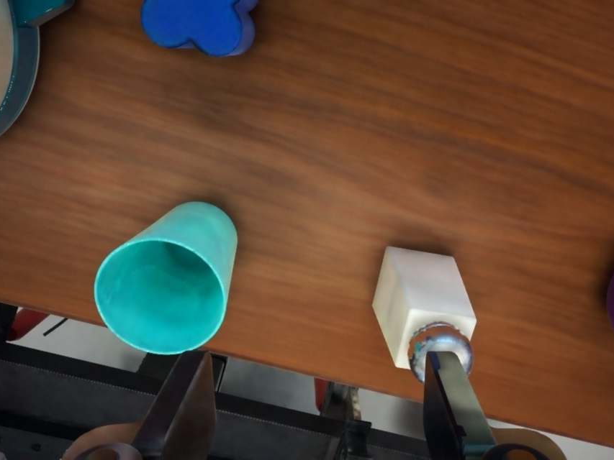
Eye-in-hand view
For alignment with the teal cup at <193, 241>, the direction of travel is left.
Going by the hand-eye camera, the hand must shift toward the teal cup up.
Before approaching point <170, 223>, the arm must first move sixty-one millimetres to the left and twenty-one millimetres up.
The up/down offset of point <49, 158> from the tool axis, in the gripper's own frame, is forty-two millimetres up.
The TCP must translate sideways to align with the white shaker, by thirty-six millimetres to the right.
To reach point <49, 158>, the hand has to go left.
